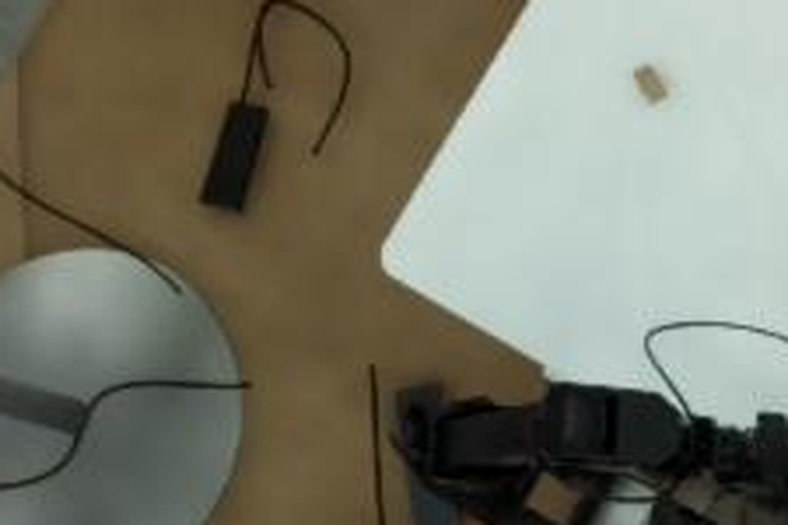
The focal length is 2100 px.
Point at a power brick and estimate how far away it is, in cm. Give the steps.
Location: (246, 131)
Opposite edges: (220, 206), (249, 105)
Span in pixels = √((249 - 220)² + (206 - 105)²) = 105 px
Real span ≈ 17.3 cm
Depth = focal length × real span / span in pixels = 2100 × 17.3 / 105 = 346.0 cm
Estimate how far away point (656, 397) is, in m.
2.066
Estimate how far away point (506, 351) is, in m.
3.285
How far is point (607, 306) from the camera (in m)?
2.483
